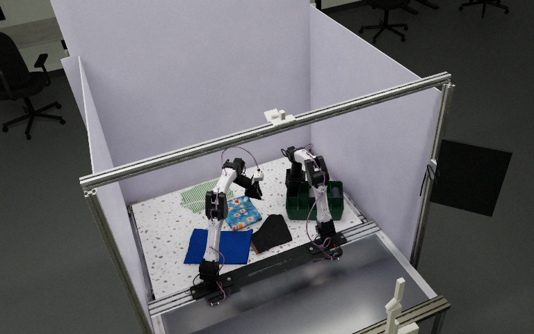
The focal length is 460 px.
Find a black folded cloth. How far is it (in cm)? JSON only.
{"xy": [272, 234], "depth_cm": 241.7}
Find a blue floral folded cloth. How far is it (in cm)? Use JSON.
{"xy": [239, 216], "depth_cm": 251.9}
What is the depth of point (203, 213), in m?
2.587
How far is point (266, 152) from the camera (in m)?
2.898
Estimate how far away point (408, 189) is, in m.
2.053
